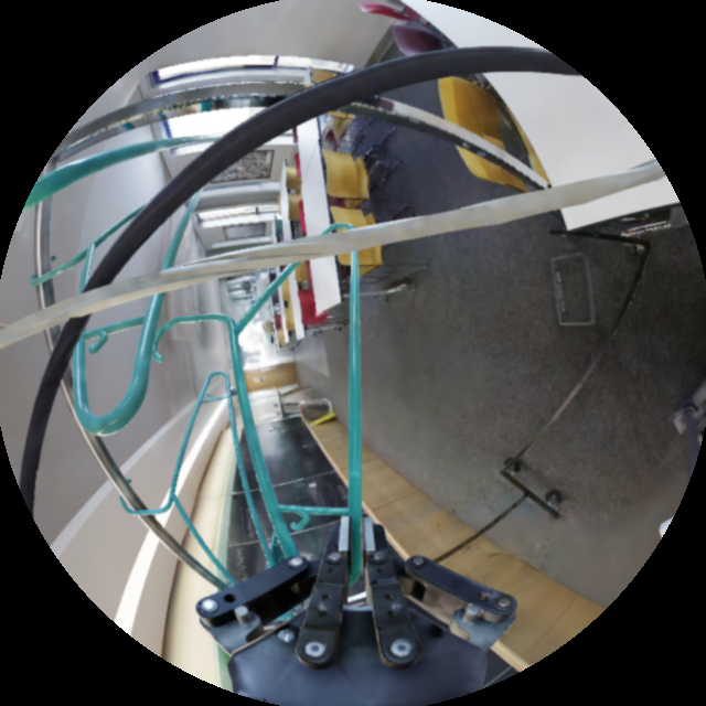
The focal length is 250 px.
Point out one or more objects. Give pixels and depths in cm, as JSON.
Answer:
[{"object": "clothes rack", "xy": [239, 98], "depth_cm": 13.7}, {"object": "green coat hanger", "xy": [353, 480], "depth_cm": 15.0}]

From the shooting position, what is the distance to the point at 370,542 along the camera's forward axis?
105mm

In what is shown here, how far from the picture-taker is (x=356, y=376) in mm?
193

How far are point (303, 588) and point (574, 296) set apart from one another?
4.529 feet

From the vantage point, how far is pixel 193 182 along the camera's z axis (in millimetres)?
25

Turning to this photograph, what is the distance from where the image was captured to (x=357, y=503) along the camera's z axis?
0.463ft

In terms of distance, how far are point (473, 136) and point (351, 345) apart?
0.371 m

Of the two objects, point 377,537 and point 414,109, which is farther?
point 414,109

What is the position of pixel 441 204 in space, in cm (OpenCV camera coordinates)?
(65.5, -109.4, 152.5)

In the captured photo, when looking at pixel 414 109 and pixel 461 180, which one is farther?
pixel 461 180

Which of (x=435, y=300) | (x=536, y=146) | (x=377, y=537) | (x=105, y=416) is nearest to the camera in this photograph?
(x=105, y=416)

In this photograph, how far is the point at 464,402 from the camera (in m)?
1.717

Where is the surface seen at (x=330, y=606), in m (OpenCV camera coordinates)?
(-0.008, 0.091, 0.056)

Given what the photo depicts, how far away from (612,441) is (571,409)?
0.996 ft

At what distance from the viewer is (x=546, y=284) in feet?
3.192

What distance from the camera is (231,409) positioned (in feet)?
1.183

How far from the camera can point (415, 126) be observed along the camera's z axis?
222 mm

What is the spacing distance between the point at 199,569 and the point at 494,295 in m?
1.758
